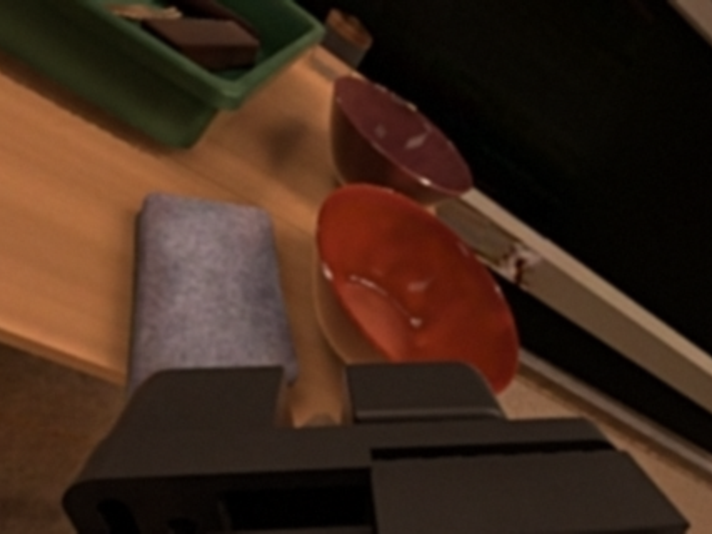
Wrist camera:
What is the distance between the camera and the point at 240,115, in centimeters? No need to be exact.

approx. 31cm

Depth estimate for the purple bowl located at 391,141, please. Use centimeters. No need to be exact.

approx. 38cm

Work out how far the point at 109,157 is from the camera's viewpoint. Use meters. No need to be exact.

approx. 0.20m

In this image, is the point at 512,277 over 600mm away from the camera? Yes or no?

yes

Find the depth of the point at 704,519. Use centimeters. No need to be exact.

approx. 125cm

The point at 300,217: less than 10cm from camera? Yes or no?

no

